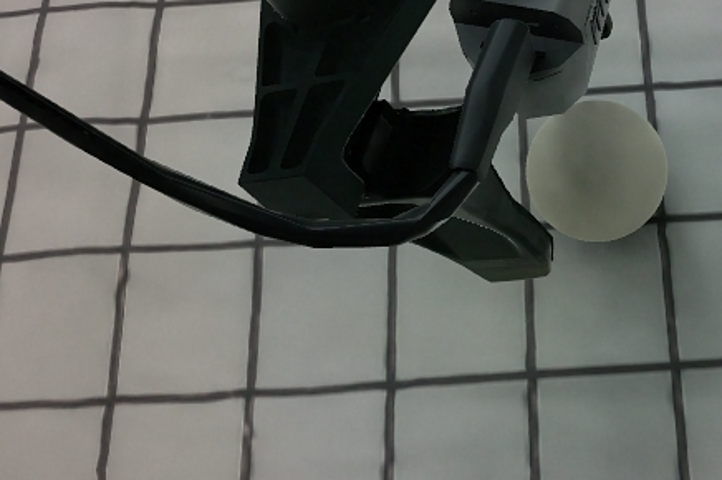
Tell me if the white table tennis ball is wider than 1.8 cm. True or false? Answer: True.
What is the depth value of the white table tennis ball (centimetres)? Answer: 39.2 cm.
